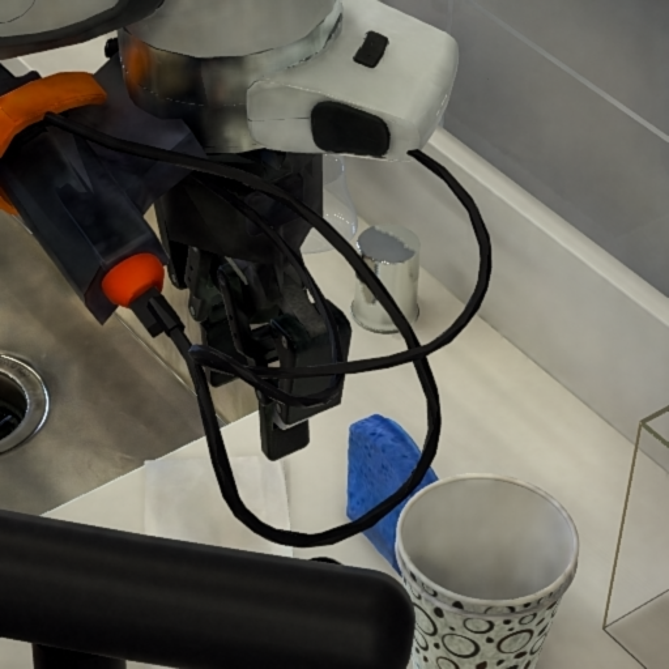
The 3D distance between the spot at pixel (214, 393) and the paper cup located at (486, 563) comes to four hundred forty-three millimetres.
Between the spot at pixel (15, 515) and the paper cup located at (486, 563), the object deeper in the scene is the paper cup located at (486, 563).
Comparing the spot at pixel (156, 648) with the spot at pixel (126, 157), the object at greater depth is the spot at pixel (126, 157).
The distance from the camera to the spot at pixel (166, 85) is eight hundred one millimetres.
The spot at pixel (373, 501) is at a depth of one thousand one hundred sixty-eight millimetres.
